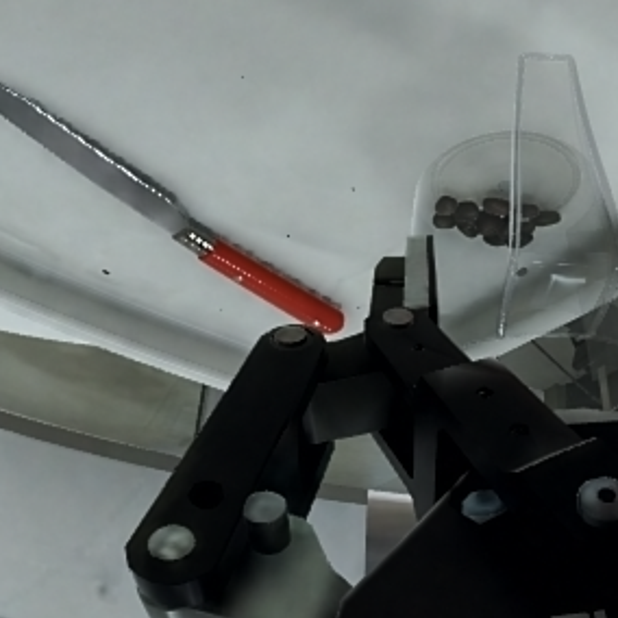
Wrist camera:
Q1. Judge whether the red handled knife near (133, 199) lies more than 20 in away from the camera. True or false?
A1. False

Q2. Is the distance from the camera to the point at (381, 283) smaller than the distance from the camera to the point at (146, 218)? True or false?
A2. True

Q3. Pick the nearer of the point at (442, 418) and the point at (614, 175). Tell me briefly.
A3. Pretty sure it's the point at (442, 418).

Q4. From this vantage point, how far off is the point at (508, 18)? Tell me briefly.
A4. Roughly 7.0 in from the viewpoint.

